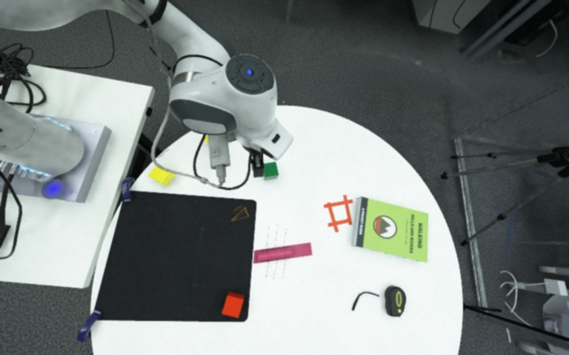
Operator: Find the distance between the tripod @ <556, 156> and the camera. Measure in cm. Digits only.
Robot: 96.2
Operator: Range to the red cube @ <233, 299> in cm? Digits only.
Robot: 61.9
Operator: Find the distance between the magenta rolled strip @ <284, 251> and the camera. Measure in cm. Digits only.
Robot: 69.9
Operator: In this picture, how far from the camera is the blue clamp @ <86, 333> in cm? Digits only.
Robot: 57.8
